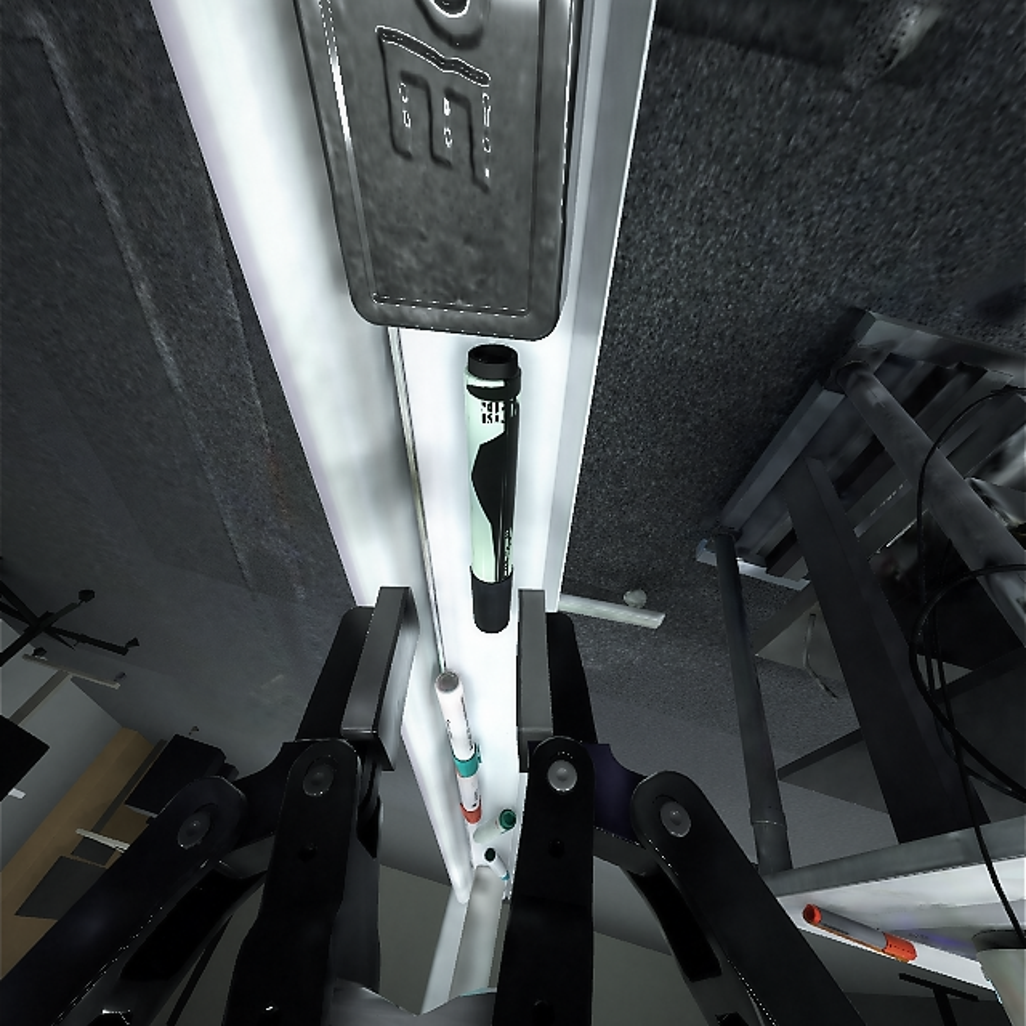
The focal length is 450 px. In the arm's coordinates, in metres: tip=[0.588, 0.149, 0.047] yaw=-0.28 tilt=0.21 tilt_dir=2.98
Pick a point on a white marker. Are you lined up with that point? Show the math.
White marker: pixel (446, 685)
Going straight down, the gripper lands at: (504, 495)
Offset right in the image ≈ -0.040 m
Offset up in the image ≈ -0.161 m
Image right, in the arm's axes = (cos(yaw), sin(yaw)) = (cos(-0.28), sin(-0.28)) = (0.961, -0.276)
Image up, in the arm's axes = (-sin(yaw), cos(yaw)) = (0.276, 0.961)
Move = offset right × image right + offset up × image up = -0.040 × (0.961, -0.276) + (-0.161) × (0.276, 0.961) = (-0.083, -0.144) m
Target = tip + move = (0.588, 0.149) + (-0.083, -0.144) = (0.505, 0.005) m
Distance to move = √((-0.083)² + (-0.144)²) = 0.166 m
Lined up (within 0.02 m)? 0.166 ≥ 0.02, so no
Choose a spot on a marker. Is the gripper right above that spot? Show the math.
Marker: pixel (492, 545)
Going straight down, the gripper lands at: (504, 495)
Offset right in the image ≈ -0.004 m
Offset up in the image ≈ -0.024 m
Image right, in the arm's axes = (cos(yaw), sin(yaw)) = (cos(-0.28), sin(-0.28)) = (0.961, -0.276)
Image up, in the arm's axes = (-sin(yaw), cos(yaw)) = (0.276, 0.961)
Move = offset right × image right + offset up × image up = -0.004 × (0.961, -0.276) + (-0.024) × (0.276, 0.961) = (-0.010, -0.022) m
Target = tip + move = (0.588, 0.149) + (-0.010, -0.022) = (0.578, 0.127) m
Distance to move = √((-0.010)² + (-0.022)²) = 0.024 m
Lined up (within 0.02 m)? 0.024 ≥ 0.02, so no
